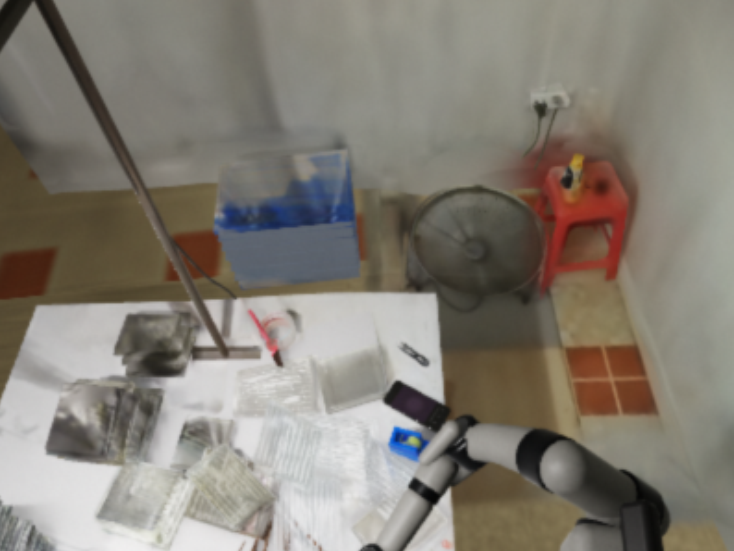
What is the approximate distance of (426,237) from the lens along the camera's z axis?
2.440 metres

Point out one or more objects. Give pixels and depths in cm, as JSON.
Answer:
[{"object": "red plastic stool", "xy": [612, 211], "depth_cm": 231.8}, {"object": "clear plastic case", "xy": [335, 376], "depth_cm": 160.4}, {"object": "stack flat cases", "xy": [21, 546], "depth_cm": 127.6}, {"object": "grey floor fan", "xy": [490, 232], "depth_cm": 232.9}]

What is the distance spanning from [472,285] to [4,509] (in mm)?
1806

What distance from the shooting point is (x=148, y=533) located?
1.371 m

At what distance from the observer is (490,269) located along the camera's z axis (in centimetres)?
243.5

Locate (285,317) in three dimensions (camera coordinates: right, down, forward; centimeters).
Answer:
(-23.0, 11.8, 171.9)

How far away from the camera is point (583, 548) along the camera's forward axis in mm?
883

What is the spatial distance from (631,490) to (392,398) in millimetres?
739

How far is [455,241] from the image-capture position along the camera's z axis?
2.395 m

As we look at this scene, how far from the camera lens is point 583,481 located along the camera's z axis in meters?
0.884

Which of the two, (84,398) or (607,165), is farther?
(607,165)

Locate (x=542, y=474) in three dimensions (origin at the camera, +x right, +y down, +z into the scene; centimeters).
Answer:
(26.1, 29.6, 91.4)

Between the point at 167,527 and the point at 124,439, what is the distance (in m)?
0.237

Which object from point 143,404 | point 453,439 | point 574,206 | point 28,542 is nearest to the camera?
point 453,439

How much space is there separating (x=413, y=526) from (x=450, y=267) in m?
1.474

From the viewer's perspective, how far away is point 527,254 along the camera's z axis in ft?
7.751

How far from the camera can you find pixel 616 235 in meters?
2.422

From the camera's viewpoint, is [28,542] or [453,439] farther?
[28,542]
